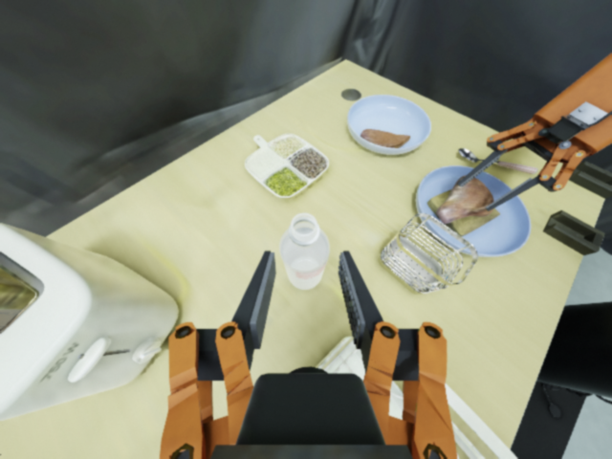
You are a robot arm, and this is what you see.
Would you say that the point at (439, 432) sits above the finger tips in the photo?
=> No.
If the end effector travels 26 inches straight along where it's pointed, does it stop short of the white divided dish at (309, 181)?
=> no
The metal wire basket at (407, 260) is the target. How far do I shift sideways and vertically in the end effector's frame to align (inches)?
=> Shift 7.4 inches right and 4.9 inches down.
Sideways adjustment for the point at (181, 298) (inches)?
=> That's 8.7 inches left.
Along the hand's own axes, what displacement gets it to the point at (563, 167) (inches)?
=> It's 14.3 inches right, 1.8 inches up and 6.3 inches forward in the gripper's frame.
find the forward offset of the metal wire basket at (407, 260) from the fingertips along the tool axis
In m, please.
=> 0.176 meters from the fingertips.
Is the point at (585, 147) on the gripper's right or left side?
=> Right.
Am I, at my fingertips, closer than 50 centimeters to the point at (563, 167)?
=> yes
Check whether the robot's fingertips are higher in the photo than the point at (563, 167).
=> No.
